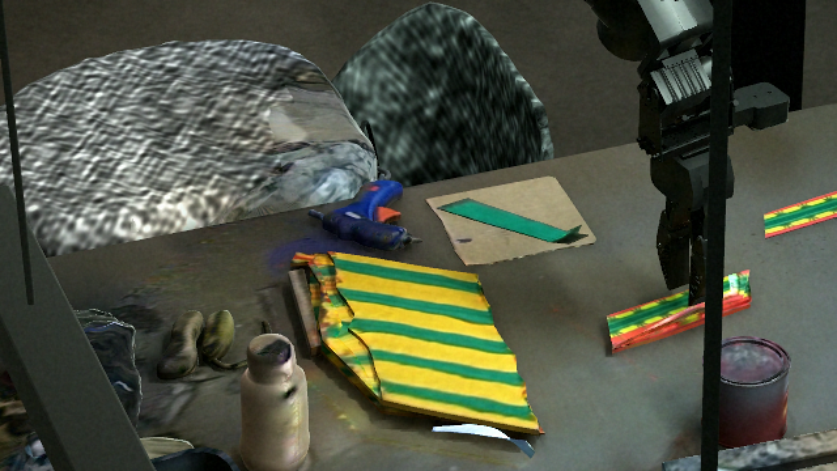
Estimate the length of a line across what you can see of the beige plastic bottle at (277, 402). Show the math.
Actual size ~ 6.8 cm
Opposite edges: (240, 402), (307, 402)
Size in pixels = 307 - 240 = 67 px
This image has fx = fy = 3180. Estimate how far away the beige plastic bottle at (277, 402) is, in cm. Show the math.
Depth = focal length * actual size / size in pixels = 3180 * 6.8 / 67 = 322.7 cm
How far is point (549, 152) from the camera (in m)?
3.849
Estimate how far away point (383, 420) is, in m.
3.368
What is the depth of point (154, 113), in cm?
388.9
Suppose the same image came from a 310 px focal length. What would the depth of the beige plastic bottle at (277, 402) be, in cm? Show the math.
Depth = focal length * actual size / size in pixels = 310 * 6.8 / 67 = 31.5 cm
